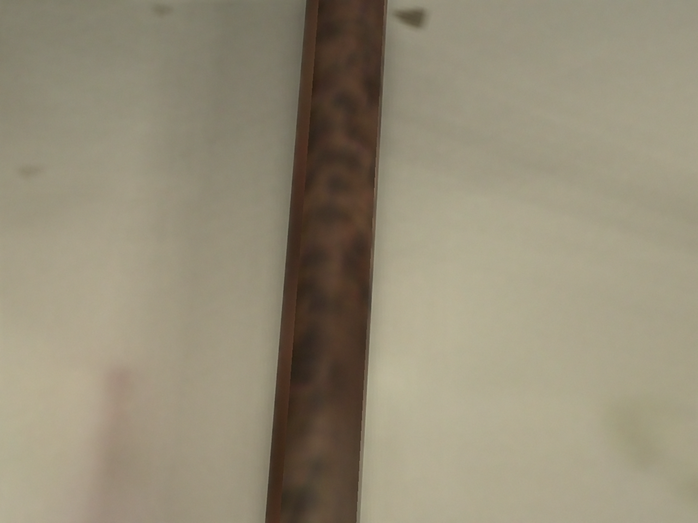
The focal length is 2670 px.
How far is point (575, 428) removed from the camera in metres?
0.57

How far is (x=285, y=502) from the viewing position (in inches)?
20.66

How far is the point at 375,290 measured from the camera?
58.3 centimetres

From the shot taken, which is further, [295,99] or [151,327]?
[295,99]

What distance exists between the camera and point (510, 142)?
616 mm

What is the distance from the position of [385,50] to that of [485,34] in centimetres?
2.6

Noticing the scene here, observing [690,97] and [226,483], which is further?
[690,97]

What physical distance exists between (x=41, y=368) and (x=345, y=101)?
9.2 centimetres

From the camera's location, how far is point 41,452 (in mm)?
544

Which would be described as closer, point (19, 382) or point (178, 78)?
point (19, 382)

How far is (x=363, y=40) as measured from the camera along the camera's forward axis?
60.1 centimetres

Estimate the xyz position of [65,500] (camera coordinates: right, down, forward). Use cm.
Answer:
(-5.7, 4.8, 53.8)

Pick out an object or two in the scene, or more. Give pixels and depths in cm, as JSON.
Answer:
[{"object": "long reddish-brown rod", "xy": [354, 82], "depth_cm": 59.3}]

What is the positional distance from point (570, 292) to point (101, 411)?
111mm

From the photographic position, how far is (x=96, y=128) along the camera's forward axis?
0.60 meters

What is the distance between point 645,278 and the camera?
598 mm

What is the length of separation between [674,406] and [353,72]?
0.10 m

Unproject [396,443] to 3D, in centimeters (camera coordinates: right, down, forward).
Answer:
(1.0, 3.8, 56.0)
